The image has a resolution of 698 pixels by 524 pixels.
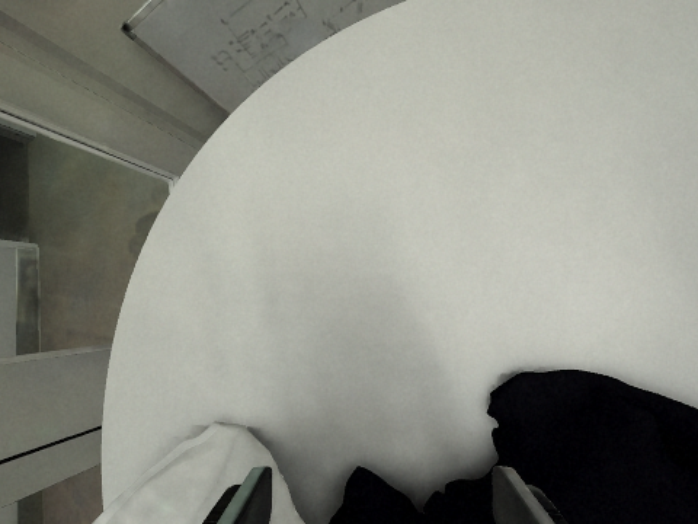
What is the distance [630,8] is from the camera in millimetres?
206

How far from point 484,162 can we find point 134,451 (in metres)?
0.533

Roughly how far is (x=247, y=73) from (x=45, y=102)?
1.761ft

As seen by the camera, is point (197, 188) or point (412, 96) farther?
point (197, 188)

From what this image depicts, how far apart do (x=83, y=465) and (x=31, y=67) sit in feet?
3.074

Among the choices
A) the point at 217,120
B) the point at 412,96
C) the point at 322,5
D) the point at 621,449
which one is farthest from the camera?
the point at 217,120

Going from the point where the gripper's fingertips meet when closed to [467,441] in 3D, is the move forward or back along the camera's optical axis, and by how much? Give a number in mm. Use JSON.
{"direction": "forward", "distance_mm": 102}

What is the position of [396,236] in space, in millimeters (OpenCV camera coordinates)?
(51, -25, 268)

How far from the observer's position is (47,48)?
829 millimetres

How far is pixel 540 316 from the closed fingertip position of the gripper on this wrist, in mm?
175

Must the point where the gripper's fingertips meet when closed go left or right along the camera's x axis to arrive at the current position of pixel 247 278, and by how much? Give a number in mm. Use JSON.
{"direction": "left", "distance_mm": 129}

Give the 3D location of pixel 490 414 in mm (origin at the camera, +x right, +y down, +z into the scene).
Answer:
(118, 123, 212)

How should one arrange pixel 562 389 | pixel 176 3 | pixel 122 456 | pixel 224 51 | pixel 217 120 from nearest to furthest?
1. pixel 562 389
2. pixel 122 456
3. pixel 176 3
4. pixel 224 51
5. pixel 217 120

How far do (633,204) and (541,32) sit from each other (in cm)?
17.5

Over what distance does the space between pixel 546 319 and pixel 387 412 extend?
16.0 cm

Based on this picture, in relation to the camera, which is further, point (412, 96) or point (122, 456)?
point (122, 456)

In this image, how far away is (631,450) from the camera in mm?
143

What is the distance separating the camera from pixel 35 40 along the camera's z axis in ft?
2.663

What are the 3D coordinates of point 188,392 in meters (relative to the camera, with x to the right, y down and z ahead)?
(-0.188, 0.157, 0.354)

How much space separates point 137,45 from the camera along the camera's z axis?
0.895 metres

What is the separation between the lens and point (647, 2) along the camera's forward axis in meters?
0.201

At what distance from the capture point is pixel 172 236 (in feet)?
1.314

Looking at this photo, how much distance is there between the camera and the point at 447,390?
23.2cm

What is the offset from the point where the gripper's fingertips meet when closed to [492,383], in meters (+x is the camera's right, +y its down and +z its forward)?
(0.107, 0.012, 0.099)

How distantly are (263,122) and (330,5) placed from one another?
0.803 meters

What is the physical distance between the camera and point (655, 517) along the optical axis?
4.67 inches

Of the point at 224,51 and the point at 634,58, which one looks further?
the point at 224,51
